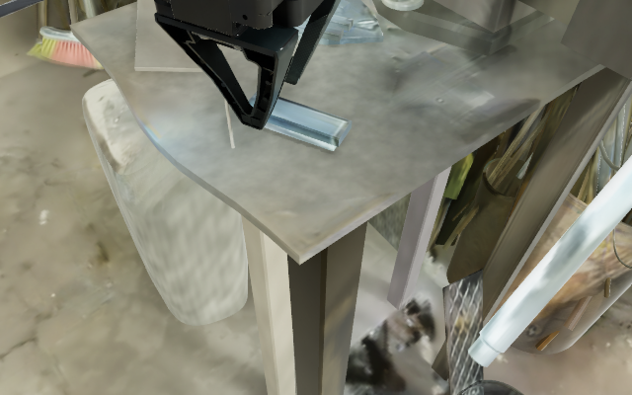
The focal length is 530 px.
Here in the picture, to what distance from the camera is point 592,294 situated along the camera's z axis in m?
1.018

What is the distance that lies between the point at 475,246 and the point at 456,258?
3.85 inches

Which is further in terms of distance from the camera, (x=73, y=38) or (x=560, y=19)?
(x=73, y=38)

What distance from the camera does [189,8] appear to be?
0.227 m

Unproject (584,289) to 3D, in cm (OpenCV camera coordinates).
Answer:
(51.1, 17.6, 101.1)

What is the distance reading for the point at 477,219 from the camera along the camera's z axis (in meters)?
1.105

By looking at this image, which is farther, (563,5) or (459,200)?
(459,200)

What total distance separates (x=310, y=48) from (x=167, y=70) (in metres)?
0.112

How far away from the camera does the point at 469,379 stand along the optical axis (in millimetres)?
926

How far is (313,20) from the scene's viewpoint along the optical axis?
0.967ft

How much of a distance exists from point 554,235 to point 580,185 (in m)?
0.257

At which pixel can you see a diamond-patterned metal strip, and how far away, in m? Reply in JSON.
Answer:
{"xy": [462, 321], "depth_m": 0.877}

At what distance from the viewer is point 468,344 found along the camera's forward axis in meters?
0.899

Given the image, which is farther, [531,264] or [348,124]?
[531,264]

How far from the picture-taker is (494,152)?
113.5 centimetres

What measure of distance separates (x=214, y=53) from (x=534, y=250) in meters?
0.910

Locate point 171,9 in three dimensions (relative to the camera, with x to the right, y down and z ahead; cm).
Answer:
(-6.6, -8.6, 24.2)

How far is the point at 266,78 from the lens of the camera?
0.272 meters
